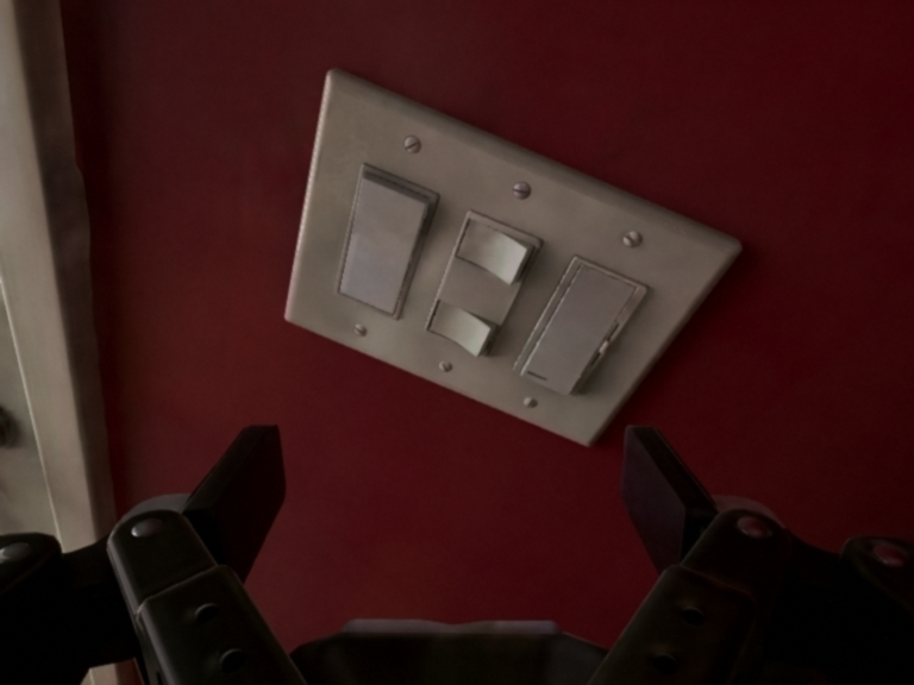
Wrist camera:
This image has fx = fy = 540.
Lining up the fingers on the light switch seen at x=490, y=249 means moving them 0.6 inches right and 1.5 inches up.
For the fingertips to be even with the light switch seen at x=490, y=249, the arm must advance 3.6 inches.
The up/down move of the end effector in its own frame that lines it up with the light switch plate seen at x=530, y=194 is 2.3 inches up.
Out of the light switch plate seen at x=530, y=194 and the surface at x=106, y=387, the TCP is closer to the light switch plate seen at x=530, y=194.
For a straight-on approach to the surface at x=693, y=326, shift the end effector 4.0 inches right and 0.2 inches up.
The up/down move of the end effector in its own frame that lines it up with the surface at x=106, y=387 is 2.6 inches down.
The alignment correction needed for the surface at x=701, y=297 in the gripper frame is 3.9 inches right and 0.8 inches up.
